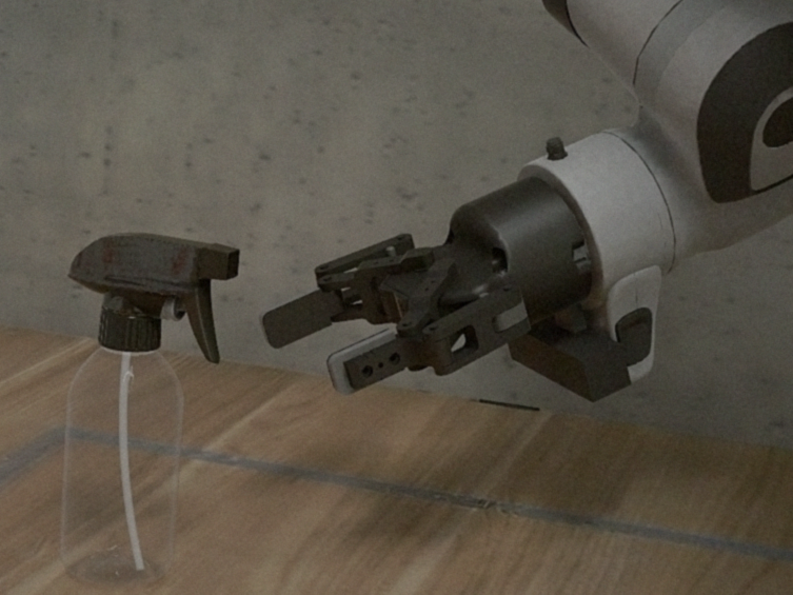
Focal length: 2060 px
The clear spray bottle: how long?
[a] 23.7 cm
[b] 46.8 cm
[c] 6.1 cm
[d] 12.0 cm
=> [d] 12.0 cm
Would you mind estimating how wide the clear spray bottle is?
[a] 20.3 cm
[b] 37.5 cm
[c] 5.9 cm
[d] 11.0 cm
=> [c] 5.9 cm
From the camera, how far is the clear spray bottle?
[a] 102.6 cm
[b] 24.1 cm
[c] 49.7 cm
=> [a] 102.6 cm
